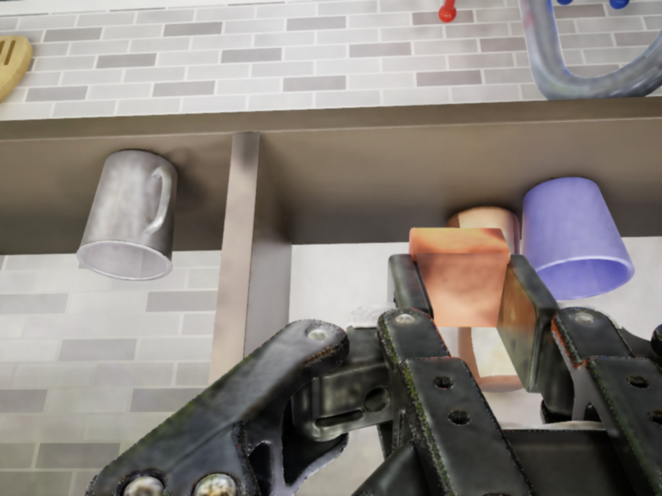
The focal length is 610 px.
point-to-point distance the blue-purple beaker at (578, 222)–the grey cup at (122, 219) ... 7.7 inches
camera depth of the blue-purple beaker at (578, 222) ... 10.6 inches
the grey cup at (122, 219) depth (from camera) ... 9.8 inches
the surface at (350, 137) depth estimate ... 10.2 inches
